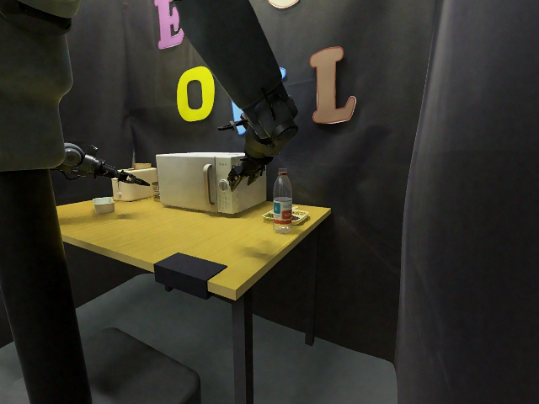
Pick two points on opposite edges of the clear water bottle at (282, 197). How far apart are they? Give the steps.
Physical size ≈ 21.7 cm
Endpoints: (282, 168), (282, 232)
Size in the image = 232 - 168 = 64 px
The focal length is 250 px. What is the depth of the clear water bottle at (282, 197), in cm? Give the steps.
Depth = focal length * physical size / size in the image = 250 * 21.7 / 64 = 84.8 cm
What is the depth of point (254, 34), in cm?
35.4
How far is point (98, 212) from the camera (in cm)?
109.1
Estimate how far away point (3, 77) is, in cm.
46.6
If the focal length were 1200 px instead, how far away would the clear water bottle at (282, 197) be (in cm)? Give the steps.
Depth = focal length * physical size / size in the image = 1200 * 21.7 / 64 = 406.9 cm
